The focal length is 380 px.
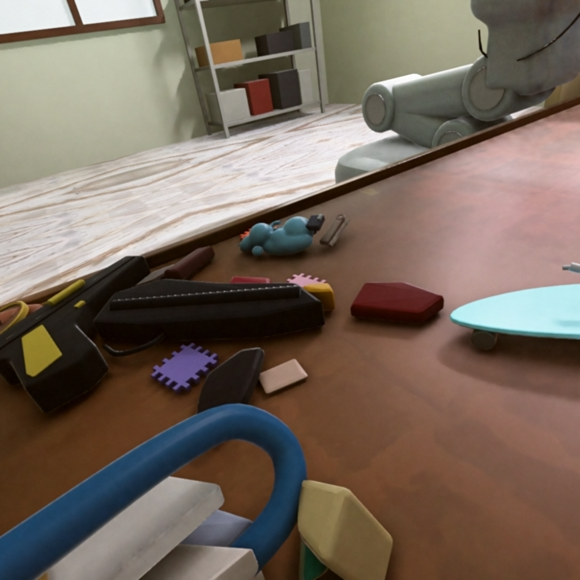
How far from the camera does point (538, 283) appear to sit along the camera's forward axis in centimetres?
32.7

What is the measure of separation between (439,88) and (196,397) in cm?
112.8

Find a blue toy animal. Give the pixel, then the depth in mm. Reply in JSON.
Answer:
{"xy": [288, 243], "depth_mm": 426}

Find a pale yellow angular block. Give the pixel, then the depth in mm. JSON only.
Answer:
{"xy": [334, 533], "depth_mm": 133}

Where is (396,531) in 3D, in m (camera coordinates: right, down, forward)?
(0.051, 0.116, 0.182)

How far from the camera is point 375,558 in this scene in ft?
0.505

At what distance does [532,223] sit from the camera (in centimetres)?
42.0

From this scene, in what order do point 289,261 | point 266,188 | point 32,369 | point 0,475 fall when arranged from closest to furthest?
point 0,475 < point 32,369 < point 289,261 < point 266,188

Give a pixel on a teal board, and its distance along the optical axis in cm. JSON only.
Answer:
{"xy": [560, 305], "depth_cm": 26.6}

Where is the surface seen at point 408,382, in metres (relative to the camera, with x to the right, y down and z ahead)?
(0.080, 0.063, 0.258)

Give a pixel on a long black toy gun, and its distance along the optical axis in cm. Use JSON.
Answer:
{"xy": [186, 313], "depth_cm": 32.5}

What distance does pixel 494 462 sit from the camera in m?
0.202

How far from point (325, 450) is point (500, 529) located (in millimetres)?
92

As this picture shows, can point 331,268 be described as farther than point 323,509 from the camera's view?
Yes

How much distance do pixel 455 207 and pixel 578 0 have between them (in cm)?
68.8

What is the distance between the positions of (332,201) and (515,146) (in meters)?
0.364

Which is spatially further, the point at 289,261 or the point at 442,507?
the point at 289,261

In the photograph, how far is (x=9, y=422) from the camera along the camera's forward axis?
0.927 ft

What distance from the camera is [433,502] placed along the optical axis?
19.0 centimetres

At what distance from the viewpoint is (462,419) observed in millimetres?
227

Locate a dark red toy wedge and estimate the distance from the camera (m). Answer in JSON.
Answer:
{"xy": [419, 301], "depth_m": 0.305}

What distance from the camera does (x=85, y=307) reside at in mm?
355
